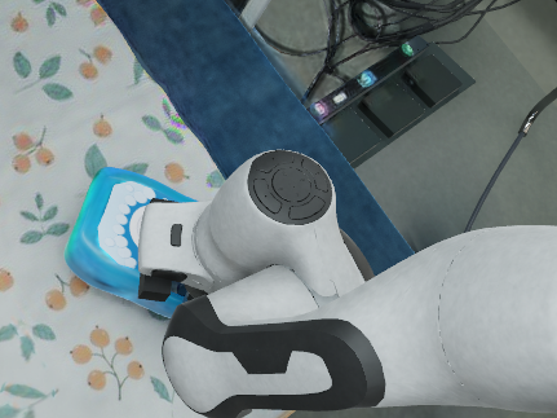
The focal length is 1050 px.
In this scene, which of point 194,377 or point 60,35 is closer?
point 194,377

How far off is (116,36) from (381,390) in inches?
28.75

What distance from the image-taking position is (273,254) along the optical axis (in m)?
0.84

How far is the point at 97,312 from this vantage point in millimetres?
1135

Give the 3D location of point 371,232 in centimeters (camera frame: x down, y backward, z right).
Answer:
(2.8, -128.2, 11.3)

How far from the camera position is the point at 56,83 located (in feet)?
3.98

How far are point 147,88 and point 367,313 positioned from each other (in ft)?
2.17

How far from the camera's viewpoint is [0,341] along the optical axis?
109.0 centimetres

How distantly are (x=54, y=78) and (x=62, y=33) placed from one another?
61mm

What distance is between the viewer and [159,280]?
94.5 centimetres

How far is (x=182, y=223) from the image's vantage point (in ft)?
3.08

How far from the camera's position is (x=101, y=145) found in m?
1.21

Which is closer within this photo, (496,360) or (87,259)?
(496,360)

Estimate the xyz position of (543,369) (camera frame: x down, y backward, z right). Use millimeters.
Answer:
(84, -557, 139)

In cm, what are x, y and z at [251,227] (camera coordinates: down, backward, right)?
(1.4, -82.2, -2.1)

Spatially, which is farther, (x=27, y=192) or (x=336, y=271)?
(x=27, y=192)

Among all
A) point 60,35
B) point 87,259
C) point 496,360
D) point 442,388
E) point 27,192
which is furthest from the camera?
point 60,35

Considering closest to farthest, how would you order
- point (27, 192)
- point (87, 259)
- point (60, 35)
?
1. point (87, 259)
2. point (27, 192)
3. point (60, 35)

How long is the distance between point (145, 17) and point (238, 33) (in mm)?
120

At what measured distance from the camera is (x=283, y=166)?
828 mm

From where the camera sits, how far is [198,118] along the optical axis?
1260 millimetres

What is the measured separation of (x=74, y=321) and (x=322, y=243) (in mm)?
402

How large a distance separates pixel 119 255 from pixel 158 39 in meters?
0.32
